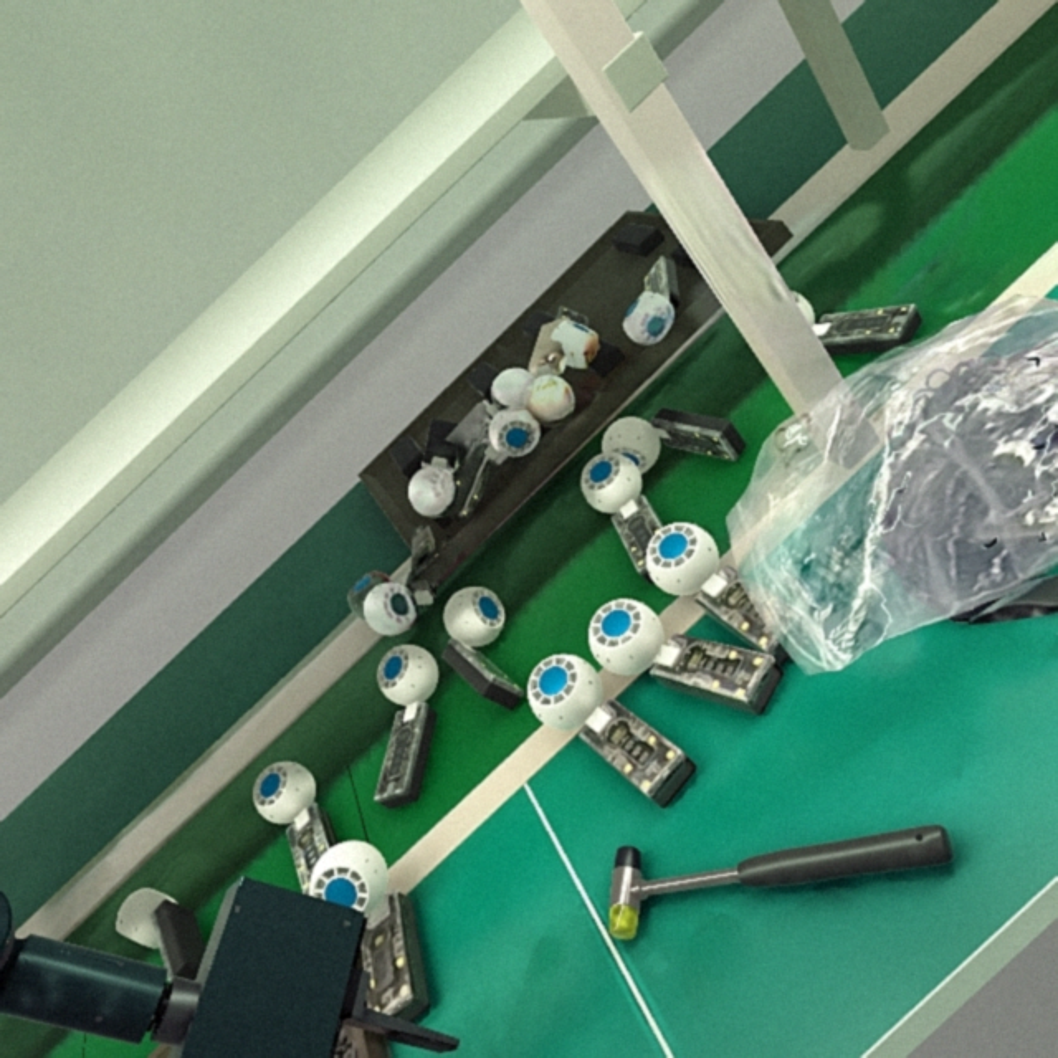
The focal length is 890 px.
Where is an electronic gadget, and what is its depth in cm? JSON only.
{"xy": [708, 663], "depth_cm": 71.2}
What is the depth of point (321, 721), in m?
1.093
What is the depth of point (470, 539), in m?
1.108
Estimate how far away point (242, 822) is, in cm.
105.6
